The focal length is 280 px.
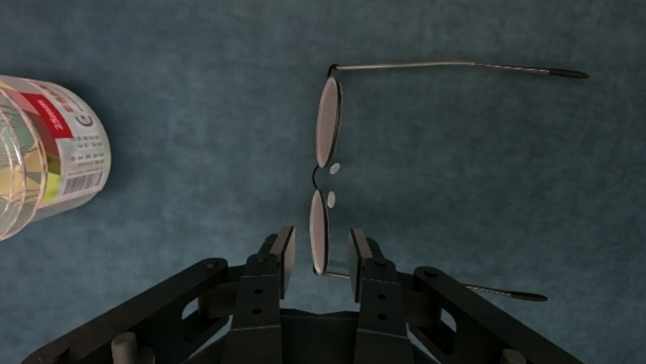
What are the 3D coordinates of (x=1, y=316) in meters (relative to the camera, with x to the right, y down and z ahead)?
(-0.256, 0.107, 0.222)

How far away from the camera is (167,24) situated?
178 millimetres

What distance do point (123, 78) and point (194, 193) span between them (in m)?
0.088

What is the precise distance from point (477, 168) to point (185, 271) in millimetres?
189

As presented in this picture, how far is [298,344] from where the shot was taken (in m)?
0.071

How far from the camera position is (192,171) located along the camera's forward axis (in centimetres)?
19.7

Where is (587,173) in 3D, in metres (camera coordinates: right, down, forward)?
(0.184, -0.006, 0.196)

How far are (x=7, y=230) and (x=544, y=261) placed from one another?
1.094ft

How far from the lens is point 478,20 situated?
17.7 cm

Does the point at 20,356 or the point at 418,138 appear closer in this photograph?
the point at 418,138

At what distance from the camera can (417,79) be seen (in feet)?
0.603

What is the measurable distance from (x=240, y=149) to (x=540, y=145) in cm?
20.6

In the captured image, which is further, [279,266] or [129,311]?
[279,266]

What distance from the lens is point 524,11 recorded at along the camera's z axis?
0.175 metres

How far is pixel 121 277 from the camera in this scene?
0.702 ft

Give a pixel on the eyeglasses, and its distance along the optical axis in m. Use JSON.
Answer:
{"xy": [330, 123], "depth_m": 0.149}

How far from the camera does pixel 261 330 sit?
64 millimetres
